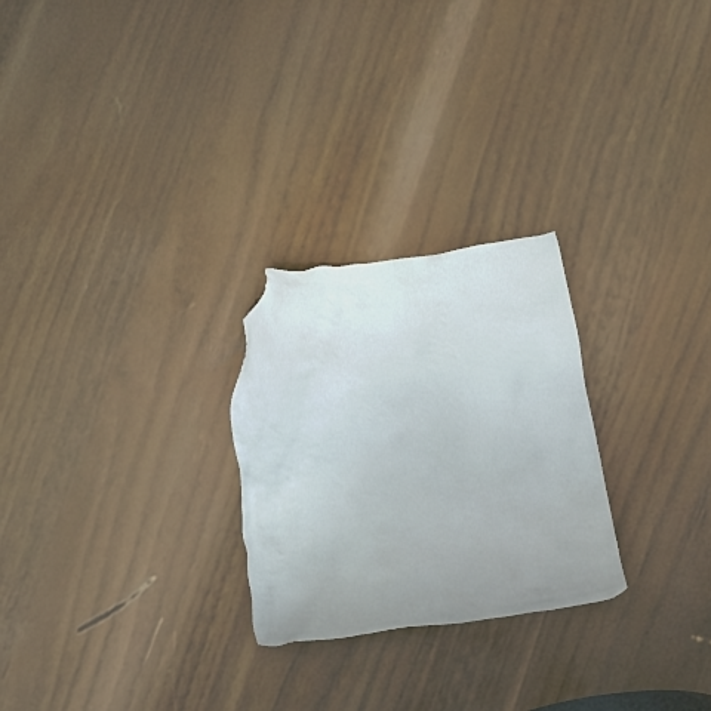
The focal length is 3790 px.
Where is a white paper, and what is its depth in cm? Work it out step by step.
Location: (462, 402)
Edge pixels: (394, 259), (442, 624)
Apparent size = sqrt((442 - 394)**2 + (624 - 259)**2) = 368 px
True size ~ 15.4 cm
Distance = focal length * true size / apparent size = 3790 * 15.4 / 368 = 158.6 cm
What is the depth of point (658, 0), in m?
1.590
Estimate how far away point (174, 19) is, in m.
1.593
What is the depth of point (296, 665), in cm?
152.9
